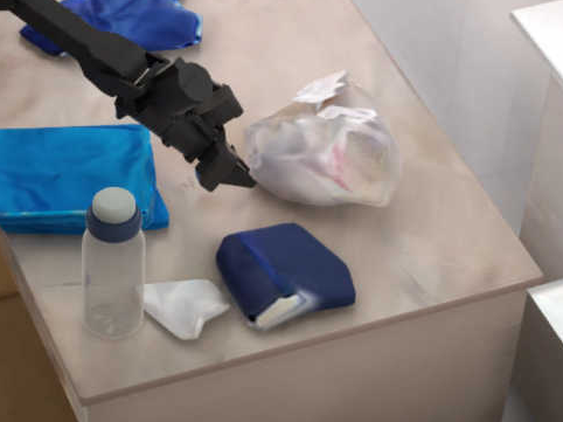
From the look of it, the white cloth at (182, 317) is 2.93 m from the camera.
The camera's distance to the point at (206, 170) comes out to 2.89 m.
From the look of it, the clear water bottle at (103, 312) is 2.89 m from the camera.
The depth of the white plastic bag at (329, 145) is 3.07 m.
